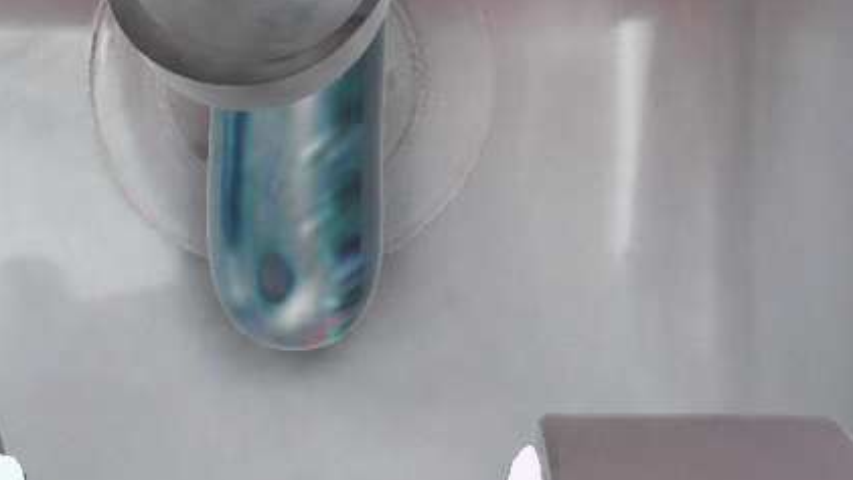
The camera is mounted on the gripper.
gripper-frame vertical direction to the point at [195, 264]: Down.
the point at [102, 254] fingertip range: 11.5 cm.
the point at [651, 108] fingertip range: 13.0 cm.
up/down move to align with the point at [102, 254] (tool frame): Down by 2.7 cm.
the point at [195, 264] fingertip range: 11.2 cm.
